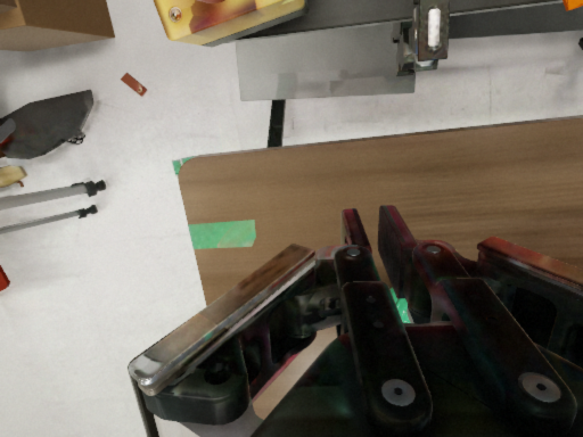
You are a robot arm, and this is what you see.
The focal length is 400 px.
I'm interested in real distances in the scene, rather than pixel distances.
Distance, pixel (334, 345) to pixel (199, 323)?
It's about 32 millimeters.
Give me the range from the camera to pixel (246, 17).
It's about 210 millimeters away.
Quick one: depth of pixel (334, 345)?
The depth is 93 millimeters.
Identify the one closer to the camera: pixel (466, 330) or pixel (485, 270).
Pixel (466, 330) is closer to the camera.
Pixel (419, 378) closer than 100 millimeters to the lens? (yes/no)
Yes.
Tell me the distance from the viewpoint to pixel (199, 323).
It's about 92 millimeters away.
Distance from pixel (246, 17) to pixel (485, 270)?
Approximately 173 millimeters.
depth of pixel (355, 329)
The camera is 87 millimeters from pixel (355, 329).
